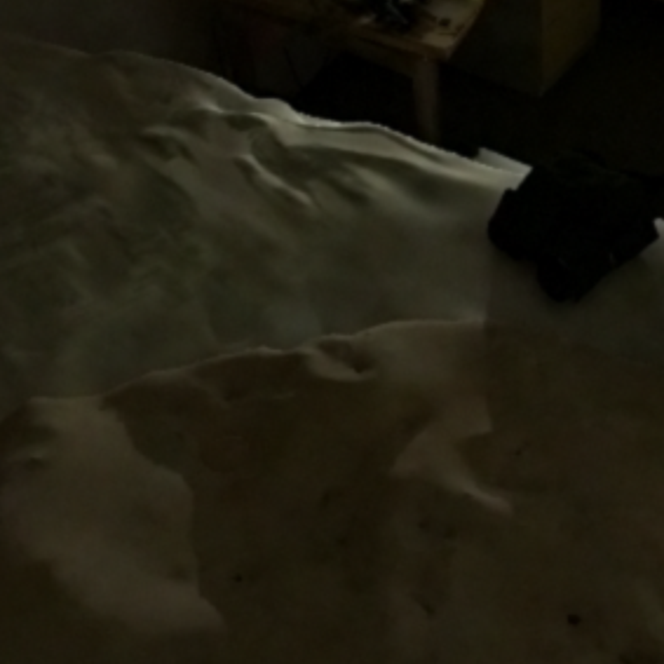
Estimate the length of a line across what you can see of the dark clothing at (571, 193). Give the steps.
Actual span ≈ 19.1 cm
Endpoints: (539, 159), (630, 258)
Apparent span = √((630 - 539)² + (258 - 159)²) = 134 px
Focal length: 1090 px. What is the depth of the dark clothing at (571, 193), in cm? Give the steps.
Depth = focal length × actual span / apparent span = 1090 × 19.1 / 134 = 155.4 cm
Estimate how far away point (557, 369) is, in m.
1.348
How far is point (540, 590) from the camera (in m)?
1.144
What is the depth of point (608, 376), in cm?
135.6
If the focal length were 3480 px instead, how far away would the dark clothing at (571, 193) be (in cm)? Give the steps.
Depth = focal length × actual span / apparent span = 3480 × 19.1 / 134 = 496.0 cm
